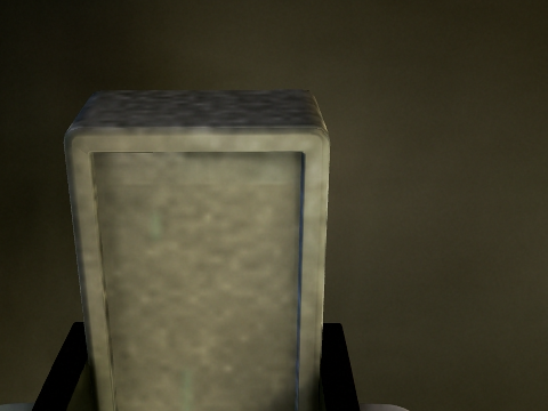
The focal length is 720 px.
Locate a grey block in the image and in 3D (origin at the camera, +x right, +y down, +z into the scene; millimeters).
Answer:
[227, 270], at (-9, 13, 146)

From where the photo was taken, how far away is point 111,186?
0.138 m

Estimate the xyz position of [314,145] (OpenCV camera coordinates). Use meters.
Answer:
(0.007, -0.011, 0.134)

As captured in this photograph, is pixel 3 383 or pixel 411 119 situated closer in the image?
pixel 411 119

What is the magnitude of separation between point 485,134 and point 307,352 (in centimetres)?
9.6

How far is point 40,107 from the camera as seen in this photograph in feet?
0.664

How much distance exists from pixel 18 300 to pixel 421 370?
13.4 cm

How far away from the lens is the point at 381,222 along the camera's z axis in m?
0.222

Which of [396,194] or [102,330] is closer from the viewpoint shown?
[102,330]

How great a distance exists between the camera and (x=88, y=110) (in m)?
0.141

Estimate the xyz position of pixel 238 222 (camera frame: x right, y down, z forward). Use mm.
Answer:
(-7, 3, 142)

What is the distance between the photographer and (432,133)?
0.693ft

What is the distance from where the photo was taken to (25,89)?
0.200 m

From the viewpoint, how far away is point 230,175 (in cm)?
13.8

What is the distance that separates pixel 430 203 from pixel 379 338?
0.162 ft

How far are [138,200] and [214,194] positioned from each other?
15mm

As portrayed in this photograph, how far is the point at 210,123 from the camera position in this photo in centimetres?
13.3

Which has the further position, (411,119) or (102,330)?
(411,119)
